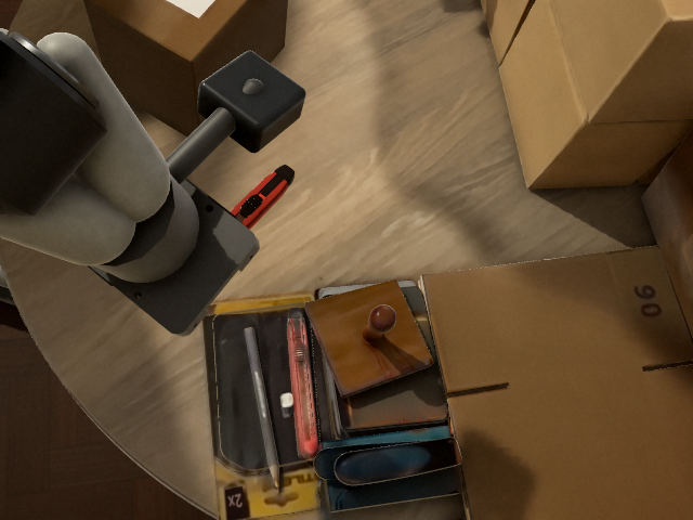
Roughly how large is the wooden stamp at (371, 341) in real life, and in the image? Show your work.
Physical size: about 8.4 cm
Opposite edges: (350, 290), (388, 381)
Apparent size = sqrt((388 - 350)^2 + (381 - 290)^2) = 99 px
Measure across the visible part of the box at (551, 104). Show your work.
Physical size: about 18.0 cm
Opposite edges: (502, 63), (638, 177)
Apparent size = sqrt((638 - 502)^2 + (177 - 63)^2) = 177 px
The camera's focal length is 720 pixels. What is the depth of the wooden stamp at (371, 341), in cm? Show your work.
Depth = focal length * physical size / apparent size = 720 * 8.4 / 99 = 61.1 cm
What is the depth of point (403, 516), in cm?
58.7
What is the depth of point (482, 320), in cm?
63.3
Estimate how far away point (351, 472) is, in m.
0.53
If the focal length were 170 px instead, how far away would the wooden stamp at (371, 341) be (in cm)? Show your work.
Depth = focal length * physical size / apparent size = 170 * 8.4 / 99 = 14.4 cm
